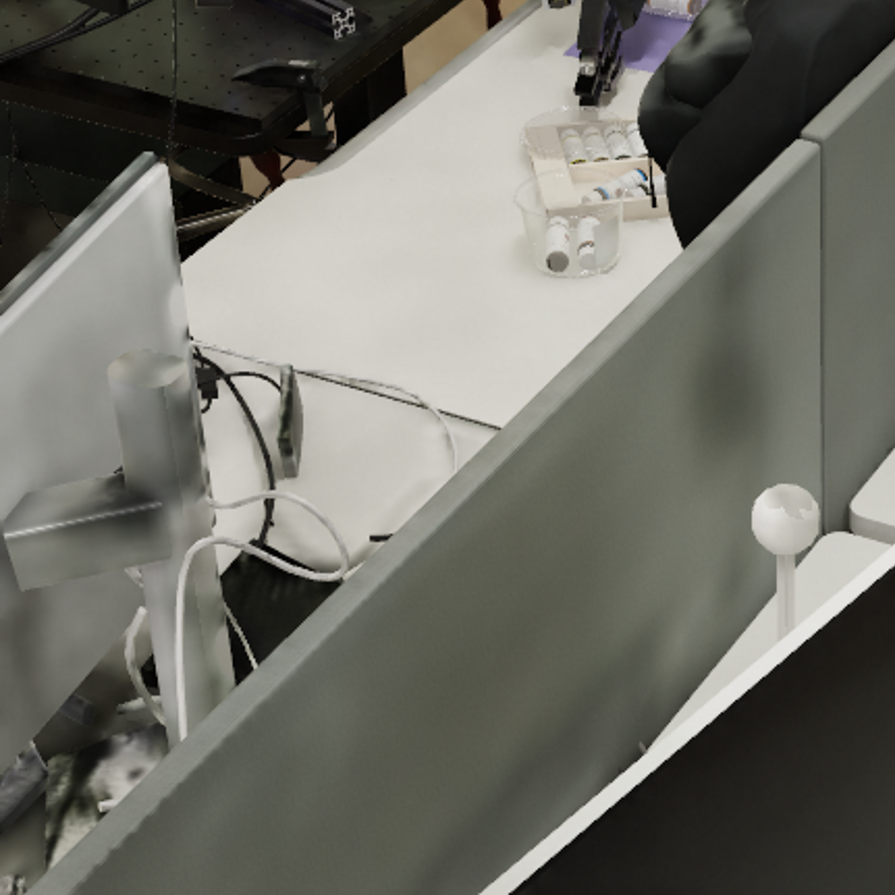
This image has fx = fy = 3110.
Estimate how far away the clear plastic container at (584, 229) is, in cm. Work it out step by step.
Physical size: about 10.1 cm
Edge pixels: (523, 222), (622, 222)
Size in the image = 622 - 523 = 99 px
Depth = focal length * physical size / size in the image = 3110 * 10.1 / 99 = 317.3 cm
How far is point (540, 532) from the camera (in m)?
2.294
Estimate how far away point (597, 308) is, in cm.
313.9
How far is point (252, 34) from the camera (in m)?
3.585
